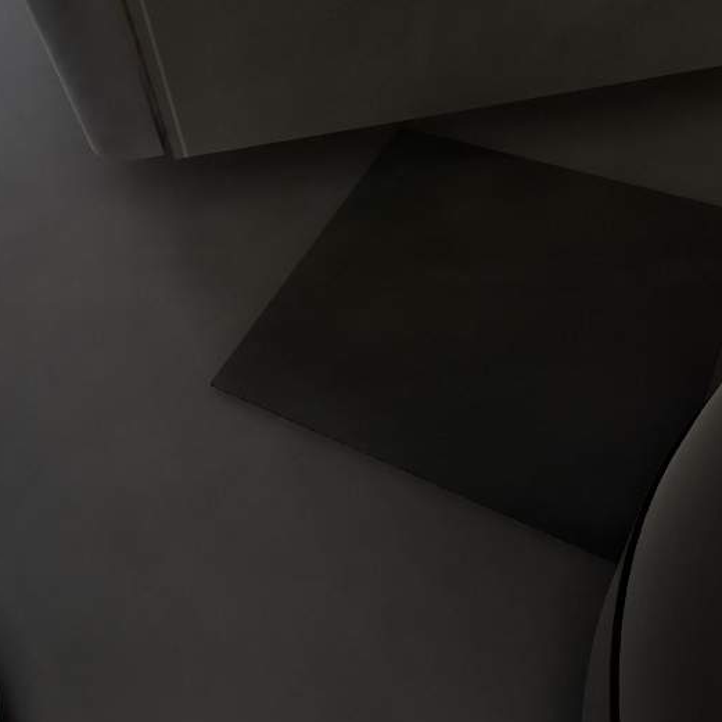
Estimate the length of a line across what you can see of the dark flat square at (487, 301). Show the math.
Physical size ≈ 10.6 cm
Endpoints: (322, 229), (705, 397)
Size in pixels = √((705 - 322)² + (397 - 229)²) = 418 px
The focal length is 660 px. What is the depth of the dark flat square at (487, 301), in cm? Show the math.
Distance = focal length × physical size / size in pixels = 660 × 10.6 / 418 = 16.7 cm
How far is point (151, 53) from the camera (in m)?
0.160
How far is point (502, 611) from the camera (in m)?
0.130
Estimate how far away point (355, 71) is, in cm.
17.0
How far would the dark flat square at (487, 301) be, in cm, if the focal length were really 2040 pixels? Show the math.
Distance = focal length × physical size / size in pixels = 2040 × 10.6 / 418 = 51.7 cm
